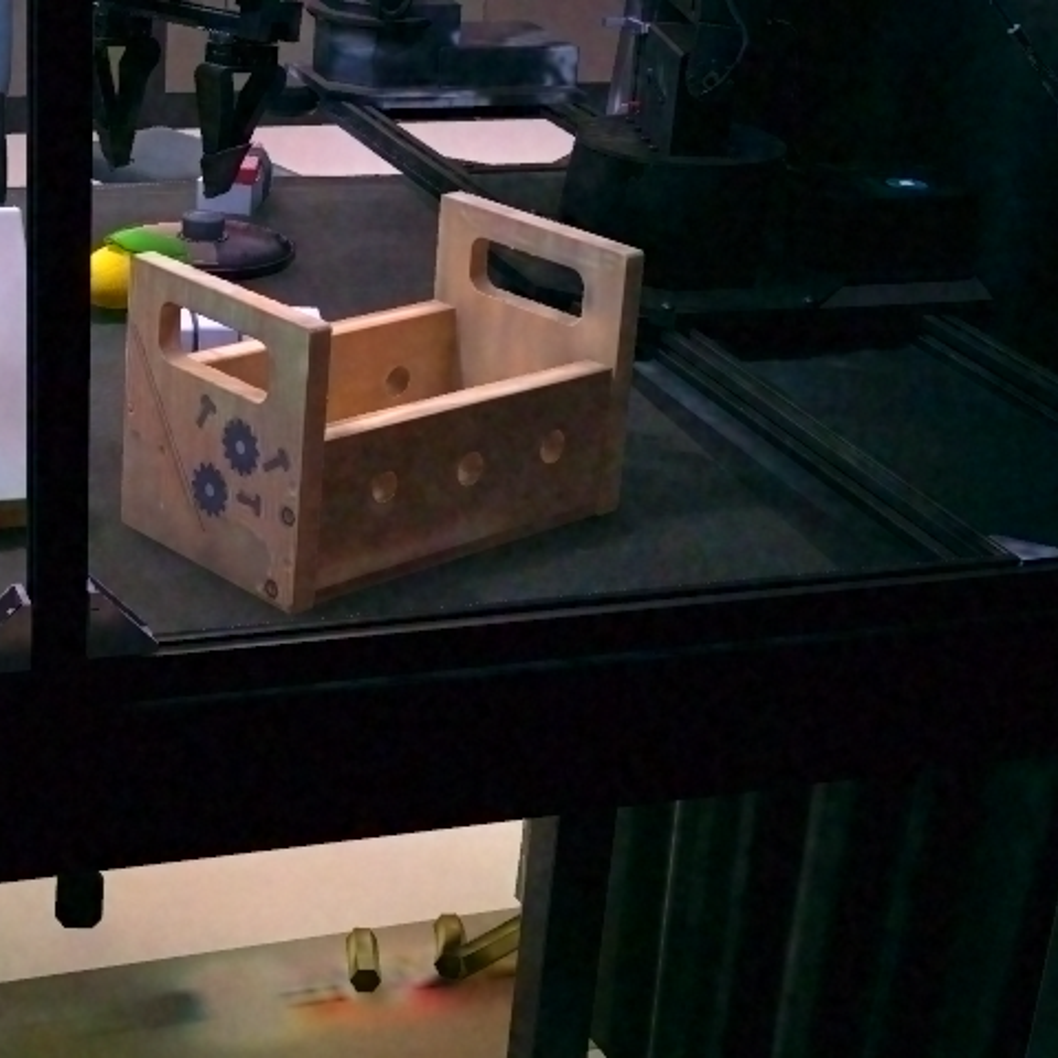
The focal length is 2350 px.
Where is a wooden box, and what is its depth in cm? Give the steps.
Location: (395, 439)
Edge pixels: (123, 451), (634, 352)
Apparent span = √((634 − 123)² + (451 − 352)²) = 521 px
Real span ≈ 24.0 cm
Depth = focal length × real span / apparent span = 2350 × 24.0 / 521 = 108.3 cm
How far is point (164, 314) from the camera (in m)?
1.024
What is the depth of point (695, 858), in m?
1.767
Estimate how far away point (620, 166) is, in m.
1.342
